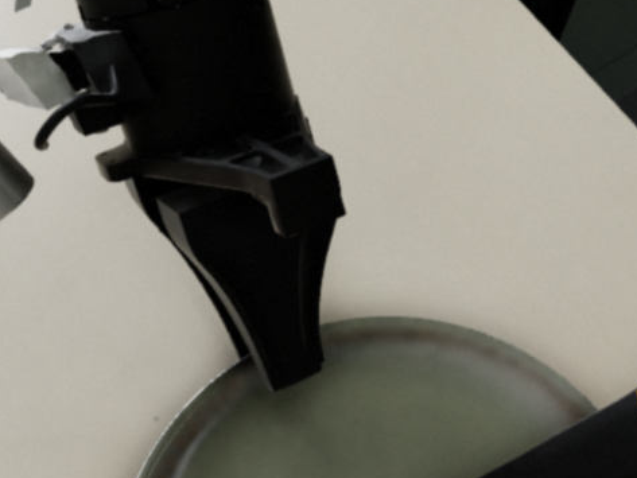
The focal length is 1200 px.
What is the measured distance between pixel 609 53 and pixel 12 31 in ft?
3.634

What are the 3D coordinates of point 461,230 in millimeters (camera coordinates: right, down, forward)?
(61, -3, 506)

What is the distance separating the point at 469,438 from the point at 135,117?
0.585ft

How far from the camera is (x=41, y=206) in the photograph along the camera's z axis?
497 mm

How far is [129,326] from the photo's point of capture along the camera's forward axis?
18.70 inches

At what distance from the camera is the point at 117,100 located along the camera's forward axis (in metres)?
0.358

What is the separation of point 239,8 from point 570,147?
208mm

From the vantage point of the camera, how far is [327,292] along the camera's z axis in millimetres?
488

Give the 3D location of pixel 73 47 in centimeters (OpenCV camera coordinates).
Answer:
(-7.3, -5.7, 37.2)

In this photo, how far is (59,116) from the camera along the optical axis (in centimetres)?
33.9

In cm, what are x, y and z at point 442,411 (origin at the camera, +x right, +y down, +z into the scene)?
(4.8, 6.7, 46.4)

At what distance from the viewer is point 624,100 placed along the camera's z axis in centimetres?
116.7

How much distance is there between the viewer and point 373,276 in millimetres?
492

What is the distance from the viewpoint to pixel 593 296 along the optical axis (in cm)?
49.5

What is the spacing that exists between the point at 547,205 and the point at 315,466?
0.156m

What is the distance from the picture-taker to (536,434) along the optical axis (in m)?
0.460

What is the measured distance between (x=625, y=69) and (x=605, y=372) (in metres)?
1.093
